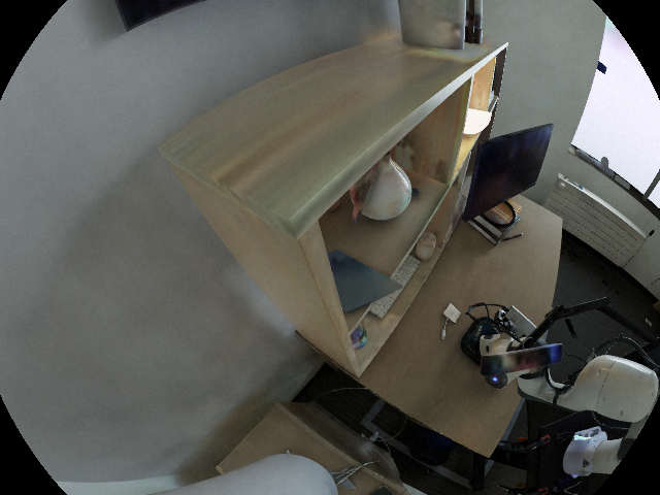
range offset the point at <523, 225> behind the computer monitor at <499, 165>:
0.275m
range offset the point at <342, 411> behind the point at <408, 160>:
0.762m
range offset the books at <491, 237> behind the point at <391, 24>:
0.464m
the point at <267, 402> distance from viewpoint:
0.990m
